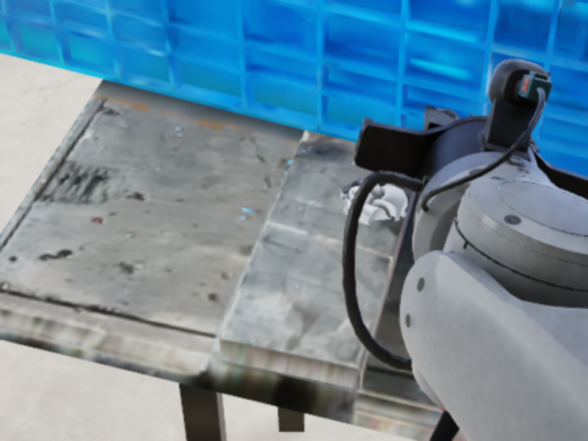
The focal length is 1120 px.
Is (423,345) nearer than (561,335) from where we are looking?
No

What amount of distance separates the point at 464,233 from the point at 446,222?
0.074 metres

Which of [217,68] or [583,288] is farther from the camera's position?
[217,68]

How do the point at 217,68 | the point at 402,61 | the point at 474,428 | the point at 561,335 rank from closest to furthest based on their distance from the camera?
the point at 561,335, the point at 474,428, the point at 402,61, the point at 217,68

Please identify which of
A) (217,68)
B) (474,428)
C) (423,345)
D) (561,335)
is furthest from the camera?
(217,68)

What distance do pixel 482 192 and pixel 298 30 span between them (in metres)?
0.410

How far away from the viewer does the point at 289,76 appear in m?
0.879

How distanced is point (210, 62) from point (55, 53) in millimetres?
165

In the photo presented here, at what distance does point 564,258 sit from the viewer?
1.466ft

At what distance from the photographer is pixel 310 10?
81.9cm

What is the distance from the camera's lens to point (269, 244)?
2.624 ft

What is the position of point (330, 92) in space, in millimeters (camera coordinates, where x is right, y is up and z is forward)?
(28, 99, 862)

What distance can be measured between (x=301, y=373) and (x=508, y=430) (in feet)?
1.074

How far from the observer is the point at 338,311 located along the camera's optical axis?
75.0 cm

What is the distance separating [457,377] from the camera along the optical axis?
44.6 cm

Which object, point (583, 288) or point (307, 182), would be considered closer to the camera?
point (583, 288)

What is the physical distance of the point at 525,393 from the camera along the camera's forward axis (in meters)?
0.410

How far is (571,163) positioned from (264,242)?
0.773 feet

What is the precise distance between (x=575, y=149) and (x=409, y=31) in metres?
0.148

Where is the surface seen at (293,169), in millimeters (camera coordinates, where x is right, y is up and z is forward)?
(0, 39, 861)

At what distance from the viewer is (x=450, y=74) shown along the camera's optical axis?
824mm

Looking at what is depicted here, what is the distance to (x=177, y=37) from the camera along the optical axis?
90.8cm

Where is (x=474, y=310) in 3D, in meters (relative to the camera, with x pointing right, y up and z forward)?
(0.071, -0.036, 0.440)
